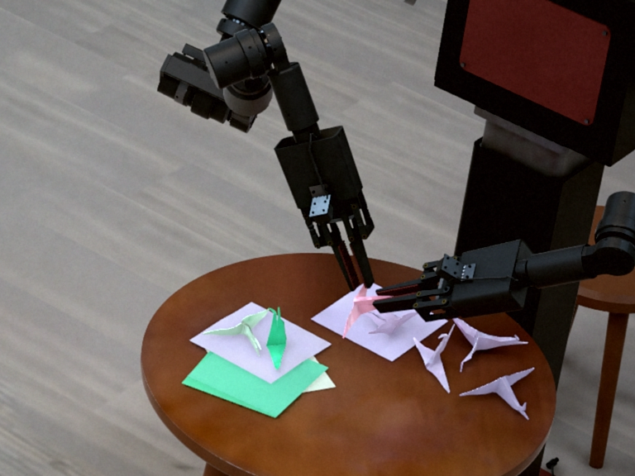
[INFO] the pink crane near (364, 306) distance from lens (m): 3.95
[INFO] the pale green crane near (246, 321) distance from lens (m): 4.06
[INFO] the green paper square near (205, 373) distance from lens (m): 3.97
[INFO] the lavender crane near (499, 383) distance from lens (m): 4.02
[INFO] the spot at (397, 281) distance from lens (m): 4.24
